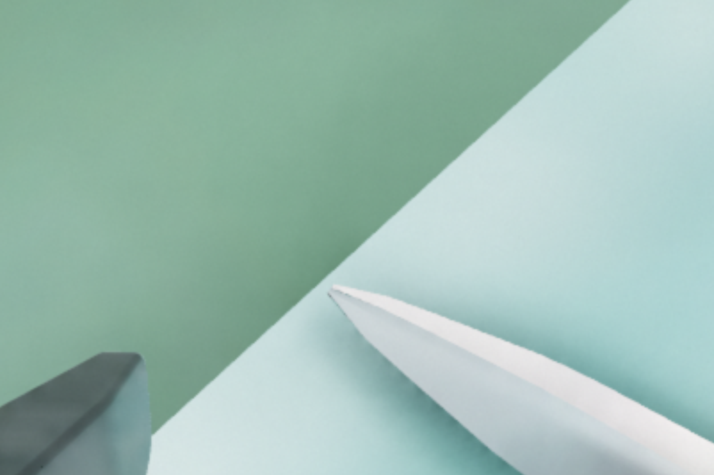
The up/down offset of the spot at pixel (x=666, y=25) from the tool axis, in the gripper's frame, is 16 mm up.
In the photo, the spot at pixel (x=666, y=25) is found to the right of the gripper.
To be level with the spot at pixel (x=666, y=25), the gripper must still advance 101 mm.
